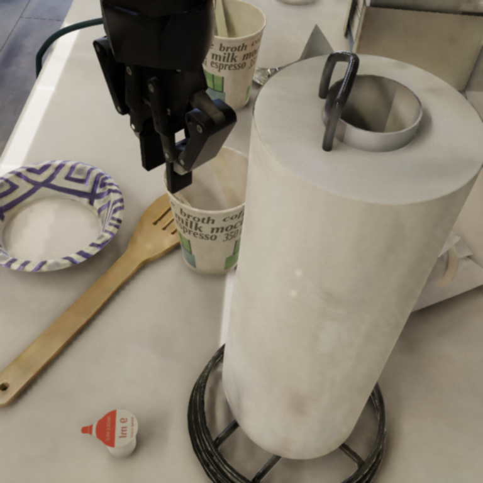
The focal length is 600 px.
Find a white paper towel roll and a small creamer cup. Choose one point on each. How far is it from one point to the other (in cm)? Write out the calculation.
White paper towel roll: pixel (321, 321), depth: about 30.7 cm
Small creamer cup: pixel (119, 439), depth: about 46.2 cm
Gap in the image plane: about 17.6 cm
Depth gap = 46.2 - 30.7 = 15.5 cm
Straight-line distance = sqrt(gap in the image plane^2 + depth gap^2) = sqrt(17.6^2 + 15.5^2) = 23.5 cm
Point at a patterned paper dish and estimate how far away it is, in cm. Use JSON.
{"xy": [79, 222], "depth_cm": 64.3}
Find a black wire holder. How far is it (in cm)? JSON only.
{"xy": [200, 426], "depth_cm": 48.6}
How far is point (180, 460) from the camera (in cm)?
48.8
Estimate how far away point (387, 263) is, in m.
0.269
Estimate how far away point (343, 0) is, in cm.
98.4
